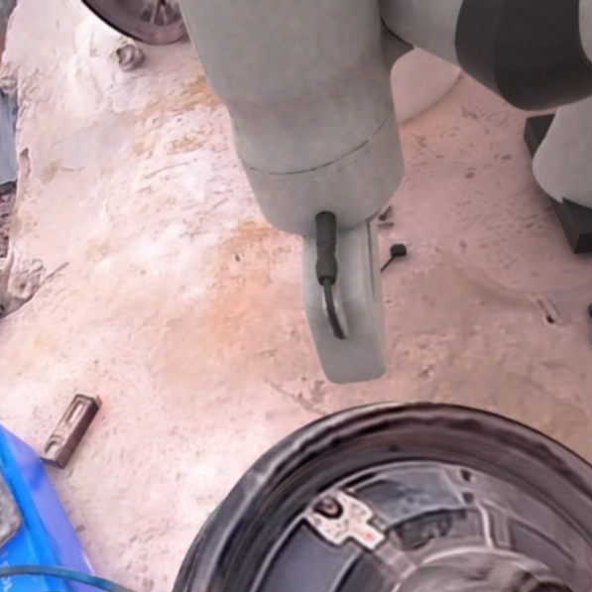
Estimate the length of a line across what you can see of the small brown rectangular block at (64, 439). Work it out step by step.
Real span ≈ 7.5 cm
Edge pixels: (49, 465), (92, 393)
Span in pixels = √((92 − 49)² + (465 − 393)²) = 84 px
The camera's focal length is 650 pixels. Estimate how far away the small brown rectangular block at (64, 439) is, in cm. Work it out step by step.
Distance = focal length × real span / span in pixels = 650 × 7.5 / 84 = 58.0 cm
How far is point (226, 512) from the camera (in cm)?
26.4
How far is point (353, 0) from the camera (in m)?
0.279
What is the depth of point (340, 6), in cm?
27.6
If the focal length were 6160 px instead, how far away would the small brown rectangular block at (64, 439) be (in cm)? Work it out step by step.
Distance = focal length × real span / span in pixels = 6160 × 7.5 / 84 = 550.0 cm
